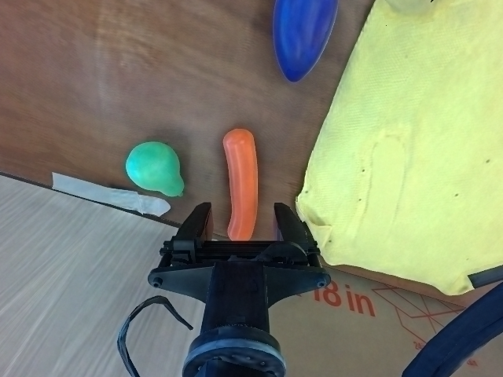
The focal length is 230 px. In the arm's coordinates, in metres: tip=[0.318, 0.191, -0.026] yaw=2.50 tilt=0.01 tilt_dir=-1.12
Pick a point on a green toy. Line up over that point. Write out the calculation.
Green toy: at (145, 159)
Going straight down, the gripper lands at: (244, 201)
Gap right in the picture ≈ -0.073 m
Gap up in the picture ≈ 0.043 m
Picture right, in the arm's axes = (cos(yaw), sin(yaw)) = (cos(2.50), sin(2.50)) = (-0.801, 0.598)
Picture up, in the arm's axes = (-sin(yaw), cos(yaw)) = (-0.598, -0.801)
Move = gap right × picture right + gap up × picture up = -0.073 × (-0.801, 0.598) + 0.043 × (-0.598, -0.801) = (0.033, -0.078) m
Target = tip + move = (0.318, 0.191) + (0.033, -0.078) = (0.351, 0.113) m
Length of the move = √(0.033² + (-0.078)²) = 0.085 m
Lined up before moving (within 0.02 m)? 0.085 ≥ 0.02, so no
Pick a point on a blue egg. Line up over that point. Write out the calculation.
Blue egg: at (297, 34)
Going straight down, the gripper lands at: (244, 201)
Gap right in the picture ≈ 0.033 m
Gap up in the picture ≈ 0.122 m
Picture right, in the arm's axes = (cos(yaw), sin(yaw)) = (cos(2.50), sin(2.50)) = (-0.801, 0.598)
Picture up, in the arm's axes = (-sin(yaw), cos(yaw)) = (-0.598, -0.801)
Move = gap right × picture right + gap up × picture up = 0.033 × (-0.801, 0.598) + 0.122 × (-0.598, -0.801) = (-0.099, -0.078) m
Target = tip + move = (0.318, 0.191) + (-0.099, -0.078) = (0.219, 0.113) m
Length of the move = √((-0.099)² + (-0.078)²) = 0.126 m
Lined up before moving (within 0.02 m)? 0.126 ≥ 0.02, so no
